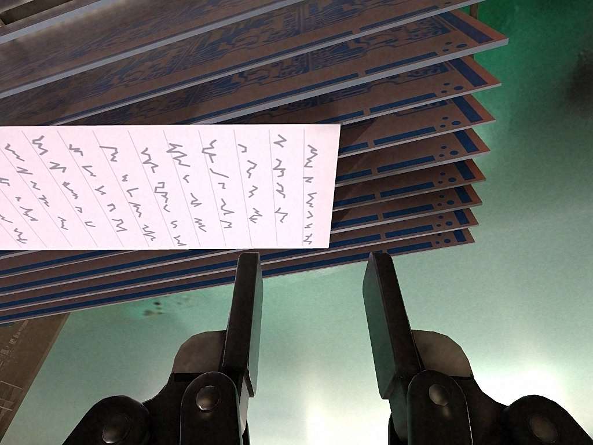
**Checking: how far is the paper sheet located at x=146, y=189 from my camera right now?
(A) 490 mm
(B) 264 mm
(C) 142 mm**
(C)

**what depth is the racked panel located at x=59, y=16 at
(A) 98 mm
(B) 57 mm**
(A)

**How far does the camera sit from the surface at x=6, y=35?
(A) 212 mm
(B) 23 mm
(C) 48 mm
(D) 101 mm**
(D)

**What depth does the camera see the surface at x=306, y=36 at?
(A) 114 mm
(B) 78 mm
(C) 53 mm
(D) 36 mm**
(A)

